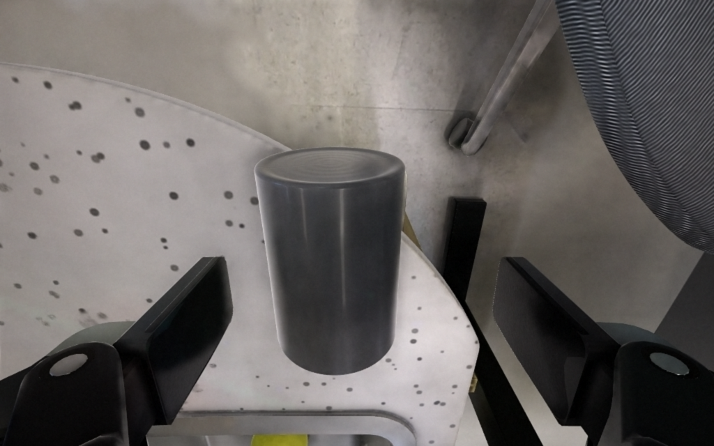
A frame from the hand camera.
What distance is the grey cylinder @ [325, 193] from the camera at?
Somewhere near 7.3 cm.
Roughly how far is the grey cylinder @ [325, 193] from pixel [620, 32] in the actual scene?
They're about 26.4 cm apart.
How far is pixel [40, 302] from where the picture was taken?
I'd say 13.6 cm.
